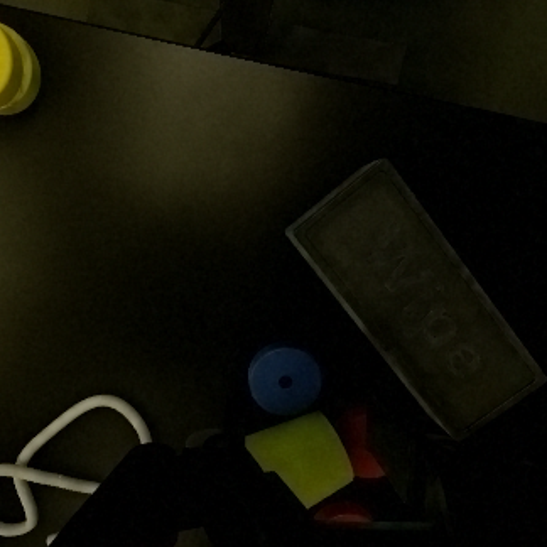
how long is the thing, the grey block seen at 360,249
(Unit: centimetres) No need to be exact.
Approximately 13 cm.

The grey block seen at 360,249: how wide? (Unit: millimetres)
Approximately 51 mm.

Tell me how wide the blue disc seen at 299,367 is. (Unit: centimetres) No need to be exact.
Approximately 4 cm.

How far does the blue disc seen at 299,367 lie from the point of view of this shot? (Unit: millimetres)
Approximately 195 mm.

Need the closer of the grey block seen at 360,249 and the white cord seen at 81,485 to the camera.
The grey block.

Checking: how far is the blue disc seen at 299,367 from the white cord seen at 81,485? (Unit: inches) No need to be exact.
Approximately 5 in.

